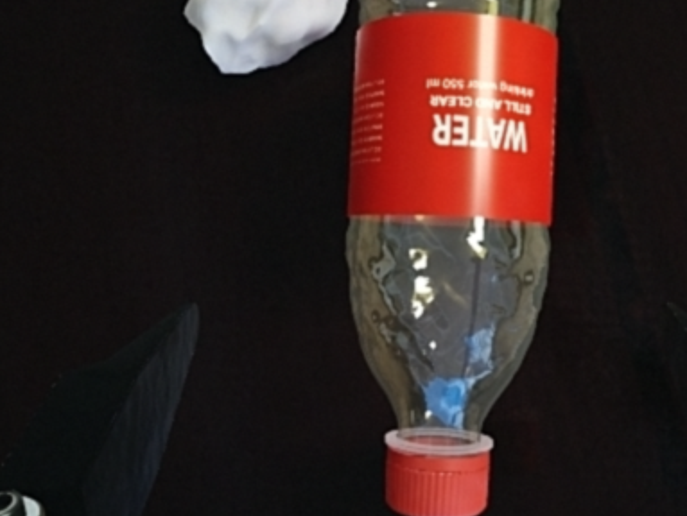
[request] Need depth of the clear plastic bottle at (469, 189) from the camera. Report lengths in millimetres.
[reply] 234
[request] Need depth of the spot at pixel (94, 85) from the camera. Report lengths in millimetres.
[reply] 367
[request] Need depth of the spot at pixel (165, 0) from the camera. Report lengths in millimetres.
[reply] 353
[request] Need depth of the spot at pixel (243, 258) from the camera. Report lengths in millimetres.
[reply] 333
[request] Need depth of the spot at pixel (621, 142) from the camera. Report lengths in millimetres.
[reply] 272
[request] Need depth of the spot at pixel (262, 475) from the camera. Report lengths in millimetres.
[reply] 325
